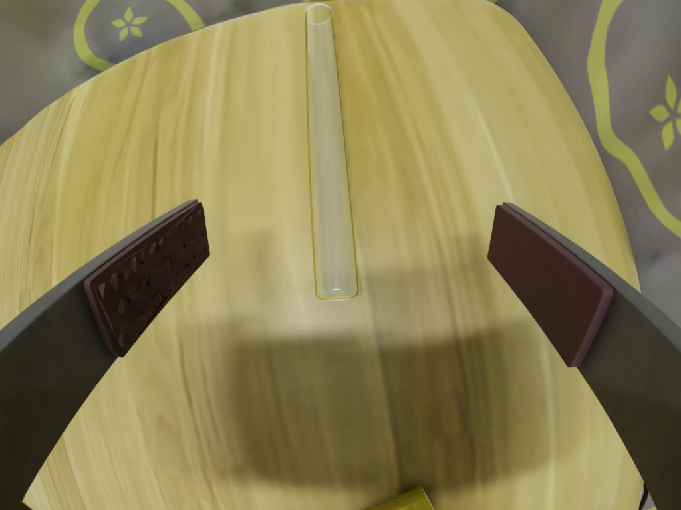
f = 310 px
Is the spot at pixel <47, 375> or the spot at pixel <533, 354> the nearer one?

the spot at pixel <47, 375>

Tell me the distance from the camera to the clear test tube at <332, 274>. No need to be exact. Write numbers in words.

thirteen centimetres

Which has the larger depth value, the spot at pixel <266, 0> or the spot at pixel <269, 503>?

the spot at pixel <266, 0>

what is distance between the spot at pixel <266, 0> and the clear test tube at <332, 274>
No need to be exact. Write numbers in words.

twenty-three centimetres

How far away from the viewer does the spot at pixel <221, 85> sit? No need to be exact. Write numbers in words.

eighteen centimetres

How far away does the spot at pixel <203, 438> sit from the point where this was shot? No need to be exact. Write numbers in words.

thirteen centimetres

